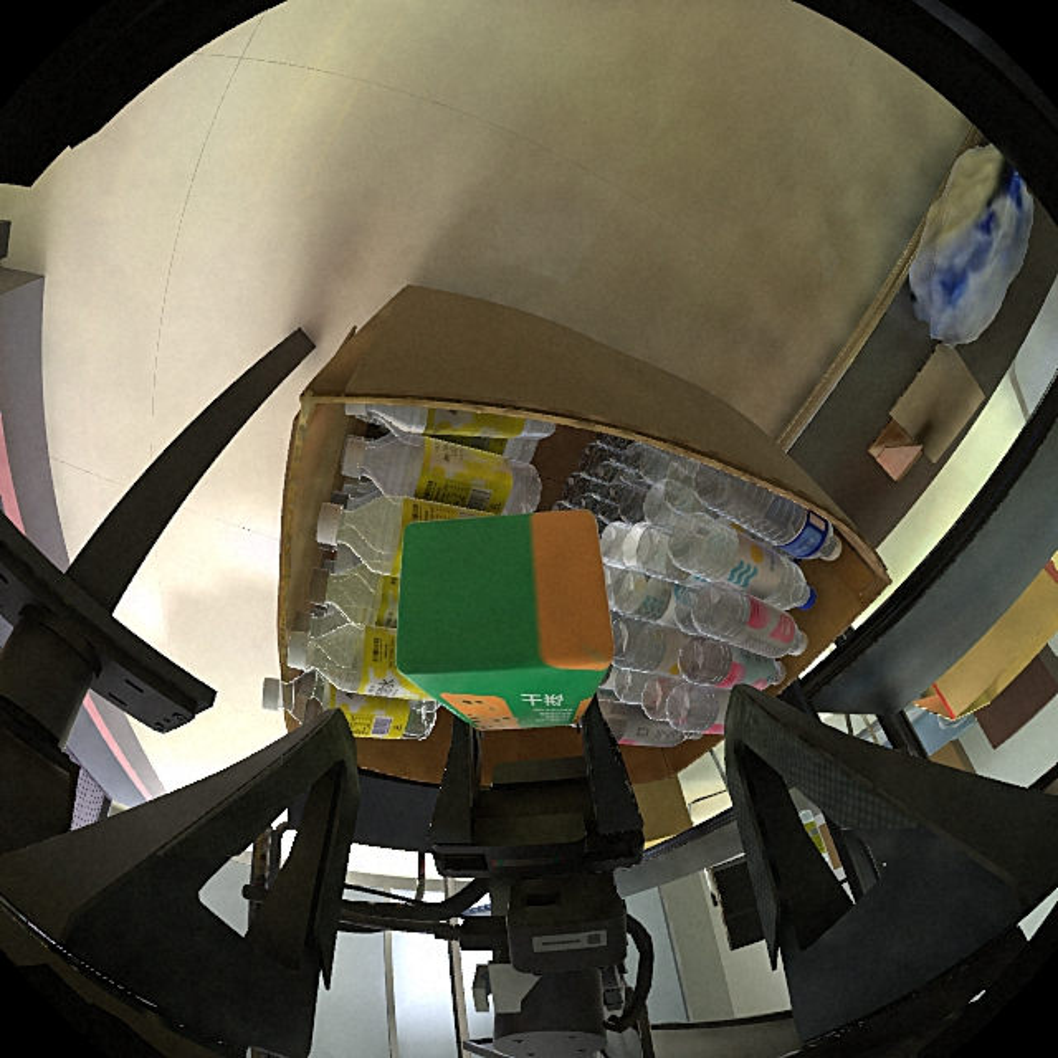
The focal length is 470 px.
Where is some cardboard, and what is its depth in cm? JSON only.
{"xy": [926, 412], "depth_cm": 69.1}
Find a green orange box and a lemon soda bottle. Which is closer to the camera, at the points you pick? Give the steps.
Green orange box: at (531, 615), depth ≈ 10.7 cm
Lemon soda bottle: at (432, 465), depth ≈ 35.8 cm
Compare the depths: 10.7 < 35.8
Closer: green orange box
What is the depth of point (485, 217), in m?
0.535
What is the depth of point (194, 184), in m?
0.415
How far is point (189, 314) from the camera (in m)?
0.538
